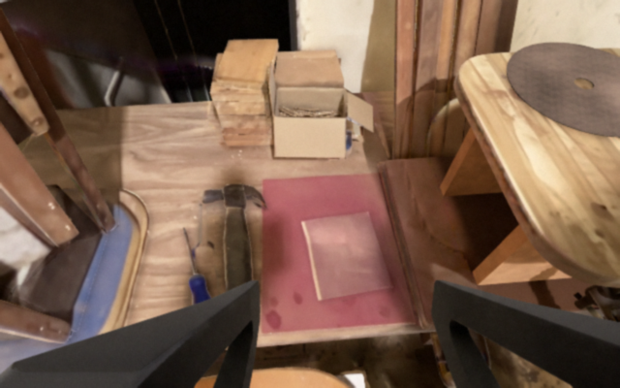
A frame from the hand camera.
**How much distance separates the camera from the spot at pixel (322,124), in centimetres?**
roughly 59.4 cm

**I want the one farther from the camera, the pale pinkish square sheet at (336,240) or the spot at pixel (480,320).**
the pale pinkish square sheet at (336,240)

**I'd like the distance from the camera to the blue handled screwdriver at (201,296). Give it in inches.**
roughly 18.7 in

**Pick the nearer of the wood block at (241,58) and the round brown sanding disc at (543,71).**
the round brown sanding disc

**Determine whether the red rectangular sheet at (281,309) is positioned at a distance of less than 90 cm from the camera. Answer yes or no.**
yes

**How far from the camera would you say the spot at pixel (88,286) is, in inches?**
roughly 18.9 in

